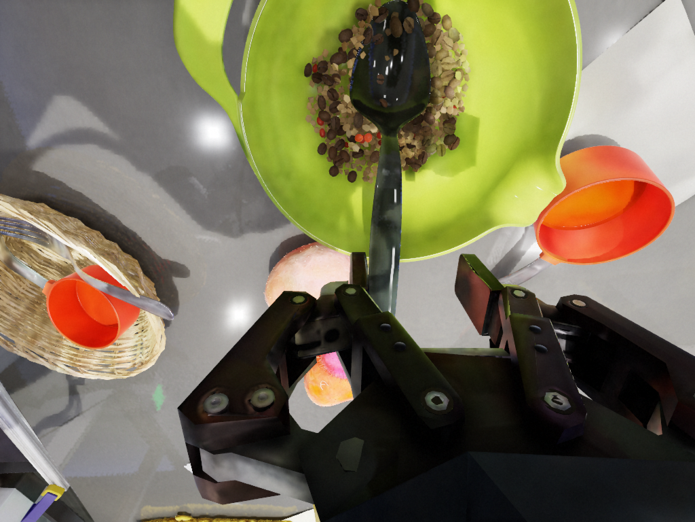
larger camera distance the dark spoon @ (402,92) or the metal fork @ (152,304): metal fork
less depth (the orange-red measuring cup @ (596,220) vs the spot at pixel (497,45)): spot at pixel (497,45)
distance from camera to the spot at pixel (31,274) (millimetres): 316
the spot at pixel (440,391) to the dark spoon @ (402,92) straight line (millimetres): 236
distance from camera to the spot at pixel (440,391) (millimetres): 75
